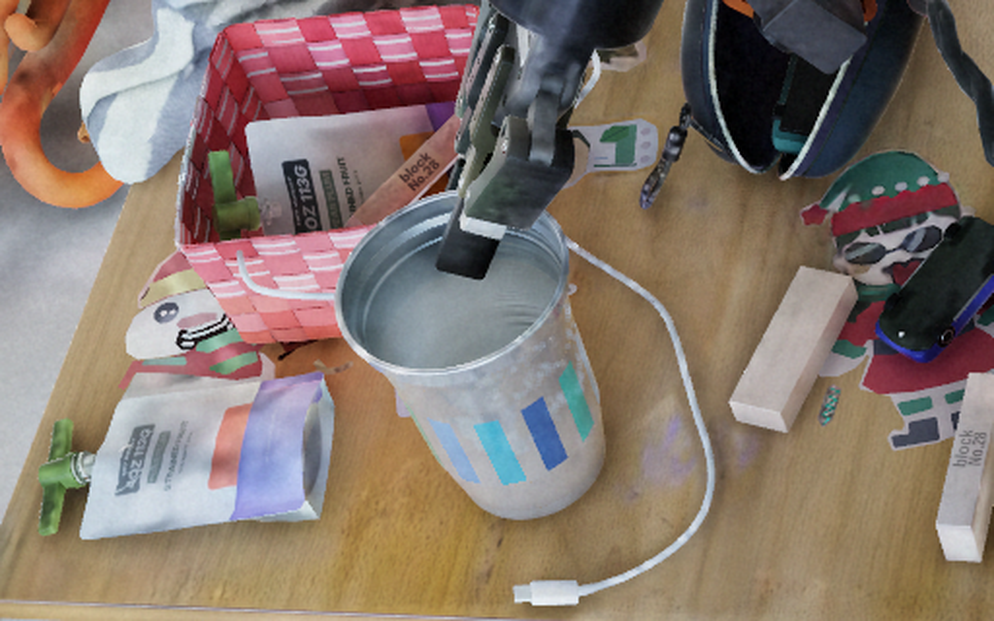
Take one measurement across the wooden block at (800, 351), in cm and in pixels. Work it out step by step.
Physical size ≈ 2.7 cm
Edge pixels: (765, 333), (822, 363)
Apparent size = √((822 - 765)² + (363 - 333)²) = 64 px
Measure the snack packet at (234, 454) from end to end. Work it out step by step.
Physical size ≈ 11.8 cm
Edge pixels: (71, 472), (331, 444)
Apparent size = √((331 - 71)² + (472 - 444)²) = 262 px
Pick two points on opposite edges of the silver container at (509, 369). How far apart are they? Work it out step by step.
Physical size ≈ 14.1 cm
Edge pixels: (433, 194), (502, 517)
Apparent size = √((502 - 433)² + (517 - 194)²) = 330 px
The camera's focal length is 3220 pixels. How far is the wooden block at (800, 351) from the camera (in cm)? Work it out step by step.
Distance from the camera = focal length × physical size / apparent size = 3220 × 2.7 / 64 = 135.8 cm
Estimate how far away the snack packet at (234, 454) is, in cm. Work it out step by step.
Distance from the camera = focal length × physical size / apparent size = 3220 × 11.8 / 262 = 145.0 cm
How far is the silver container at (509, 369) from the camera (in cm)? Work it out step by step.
Distance from the camera = focal length × physical size / apparent size = 3220 × 14.1 / 330 = 137.6 cm
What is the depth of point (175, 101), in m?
1.557
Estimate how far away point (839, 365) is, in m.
1.361
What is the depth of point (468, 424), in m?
1.296
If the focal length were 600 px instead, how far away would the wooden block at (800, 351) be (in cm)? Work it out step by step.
Distance from the camera = focal length × physical size / apparent size = 600 × 2.7 / 64 = 25.3 cm
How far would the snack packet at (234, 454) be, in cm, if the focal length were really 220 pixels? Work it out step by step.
Distance from the camera = focal length × physical size / apparent size = 220 × 11.8 / 262 = 9.9 cm
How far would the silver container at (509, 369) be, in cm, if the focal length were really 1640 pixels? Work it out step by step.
Distance from the camera = focal length × physical size / apparent size = 1640 × 14.1 / 330 = 70.1 cm
